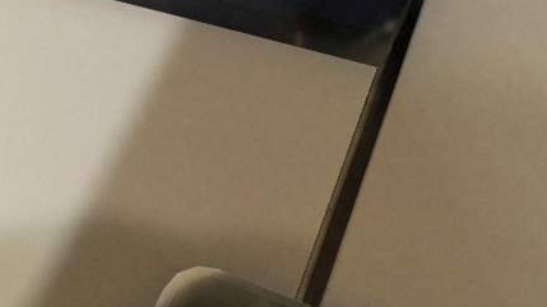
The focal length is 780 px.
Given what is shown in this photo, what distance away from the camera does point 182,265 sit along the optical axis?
0.166 metres

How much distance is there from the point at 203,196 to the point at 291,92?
0.036m

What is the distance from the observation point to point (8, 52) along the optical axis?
193mm

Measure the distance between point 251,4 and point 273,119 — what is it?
1.13 inches

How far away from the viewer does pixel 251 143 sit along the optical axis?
7.21 inches

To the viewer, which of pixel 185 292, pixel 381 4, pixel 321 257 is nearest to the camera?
pixel 185 292

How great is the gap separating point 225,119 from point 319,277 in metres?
0.045

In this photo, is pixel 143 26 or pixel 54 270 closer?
pixel 54 270

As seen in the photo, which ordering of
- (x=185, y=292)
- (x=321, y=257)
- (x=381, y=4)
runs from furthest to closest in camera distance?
1. (x=381, y=4)
2. (x=321, y=257)
3. (x=185, y=292)

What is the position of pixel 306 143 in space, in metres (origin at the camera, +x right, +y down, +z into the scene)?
(0.008, -0.002, 0.184)

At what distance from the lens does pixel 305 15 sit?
0.619ft

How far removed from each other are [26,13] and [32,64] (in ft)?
0.056

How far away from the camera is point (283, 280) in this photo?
166 mm

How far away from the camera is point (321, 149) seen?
0.602 feet

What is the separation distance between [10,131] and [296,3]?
0.246 feet

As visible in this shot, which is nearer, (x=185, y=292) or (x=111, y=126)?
(x=185, y=292)

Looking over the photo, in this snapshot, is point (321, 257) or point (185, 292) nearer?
point (185, 292)

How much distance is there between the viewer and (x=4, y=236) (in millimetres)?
167

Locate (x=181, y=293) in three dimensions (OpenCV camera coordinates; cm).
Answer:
(-1.8, 2.7, 14.7)

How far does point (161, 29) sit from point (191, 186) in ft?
0.153

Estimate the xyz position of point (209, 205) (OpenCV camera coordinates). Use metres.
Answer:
(-0.014, 0.012, 0.174)

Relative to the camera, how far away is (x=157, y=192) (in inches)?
6.89

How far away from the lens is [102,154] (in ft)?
0.588
